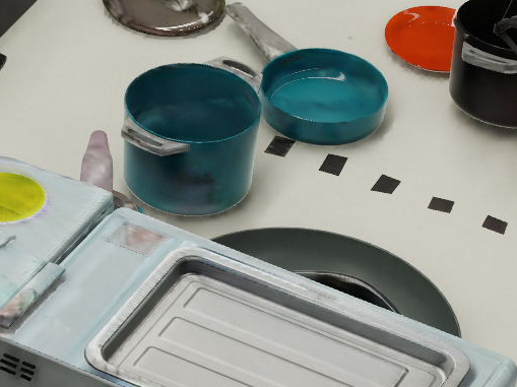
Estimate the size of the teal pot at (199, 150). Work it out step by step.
True size ~ 11.3 cm
Opposite edges: (121, 128), (256, 140)
Size in pixels = sqrt((256 - 121)**2 + (140 - 128)**2) = 136 px
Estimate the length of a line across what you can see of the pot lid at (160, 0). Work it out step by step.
True size ~ 11.3 cm
Opposite edges: (101, 0), (225, 0)
Size in pixels = 225 - 101 = 124 px
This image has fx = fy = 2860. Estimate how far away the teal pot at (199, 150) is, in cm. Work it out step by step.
Distance = focal length * true size / size in pixels = 2860 * 11.3 / 136 = 237.6 cm
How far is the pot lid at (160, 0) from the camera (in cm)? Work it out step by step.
Distance = focal length * true size / size in pixels = 2860 * 11.3 / 124 = 260.6 cm
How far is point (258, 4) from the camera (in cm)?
261.8
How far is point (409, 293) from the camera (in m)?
2.277
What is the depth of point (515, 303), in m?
2.311
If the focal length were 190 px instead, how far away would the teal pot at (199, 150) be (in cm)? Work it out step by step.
Distance = focal length * true size / size in pixels = 190 * 11.3 / 136 = 15.8 cm
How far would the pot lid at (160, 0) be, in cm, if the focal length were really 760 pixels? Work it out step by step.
Distance = focal length * true size / size in pixels = 760 * 11.3 / 124 = 69.3 cm
